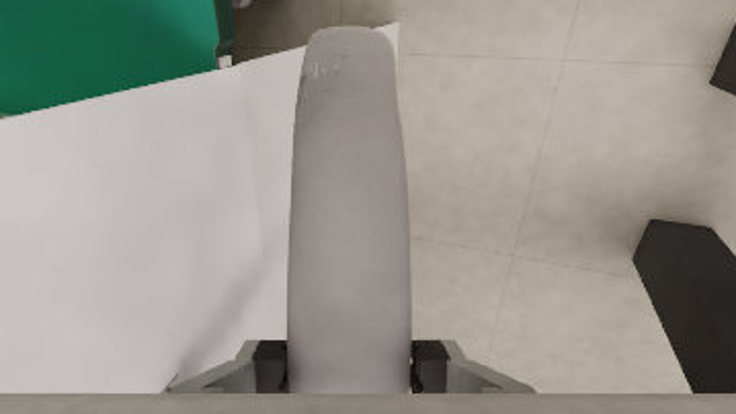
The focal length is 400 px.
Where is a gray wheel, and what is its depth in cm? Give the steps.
Pixel: (355, 287)
Edges: (289, 210), (409, 210)
Span in pixels = 409 − 289 = 120 px
True span ≈ 4.0 cm
Depth = focal length × true span ÷ span in pixels = 400 × 4.0 ÷ 120 = 13.3 cm
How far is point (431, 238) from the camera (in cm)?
137.7
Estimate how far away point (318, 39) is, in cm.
17.7
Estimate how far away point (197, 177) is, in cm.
38.9
